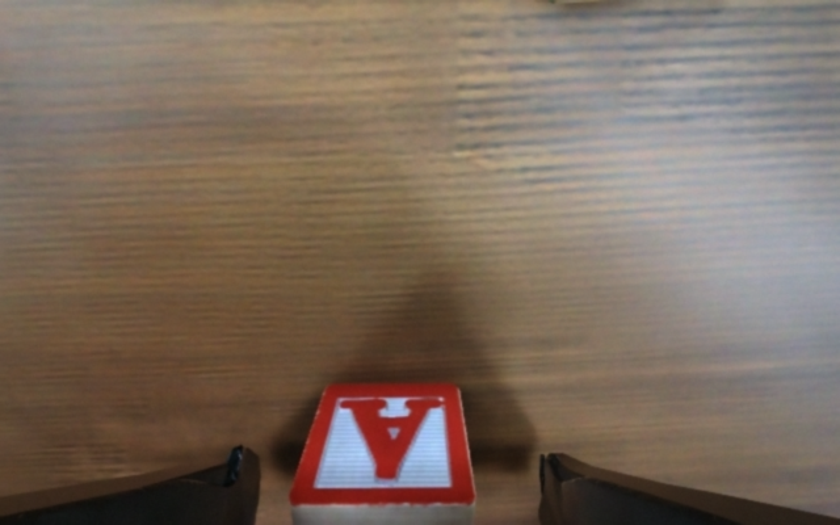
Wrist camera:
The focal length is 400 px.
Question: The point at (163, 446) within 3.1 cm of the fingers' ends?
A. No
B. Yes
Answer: A

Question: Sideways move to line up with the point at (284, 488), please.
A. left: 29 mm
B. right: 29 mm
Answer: A

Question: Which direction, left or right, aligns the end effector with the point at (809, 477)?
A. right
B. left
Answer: A

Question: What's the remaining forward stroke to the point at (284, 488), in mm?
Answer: 10 mm

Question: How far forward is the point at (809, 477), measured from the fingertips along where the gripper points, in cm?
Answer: 1.0 cm

